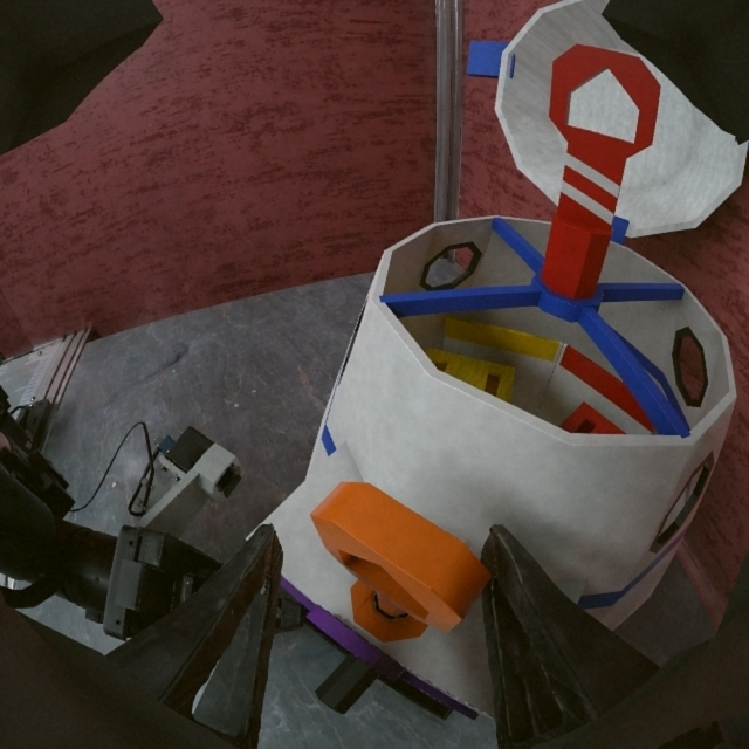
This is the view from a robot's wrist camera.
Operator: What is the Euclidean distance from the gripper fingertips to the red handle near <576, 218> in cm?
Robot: 14.3 centimetres
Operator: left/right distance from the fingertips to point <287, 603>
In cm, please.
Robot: left 5.4 centimetres
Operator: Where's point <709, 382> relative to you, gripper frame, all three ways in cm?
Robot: right 17.9 centimetres, up 1.7 centimetres and forward 6.8 centimetres
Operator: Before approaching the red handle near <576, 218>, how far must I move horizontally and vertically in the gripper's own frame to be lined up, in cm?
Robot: right 7.9 centimetres and up 8.6 centimetres
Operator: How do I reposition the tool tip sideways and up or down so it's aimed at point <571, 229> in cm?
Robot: right 7.4 centimetres and up 8.1 centimetres
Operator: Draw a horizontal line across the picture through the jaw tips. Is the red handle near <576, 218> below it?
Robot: no
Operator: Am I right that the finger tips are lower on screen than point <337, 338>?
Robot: yes
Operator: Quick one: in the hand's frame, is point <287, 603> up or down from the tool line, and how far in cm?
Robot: down 11.8 centimetres
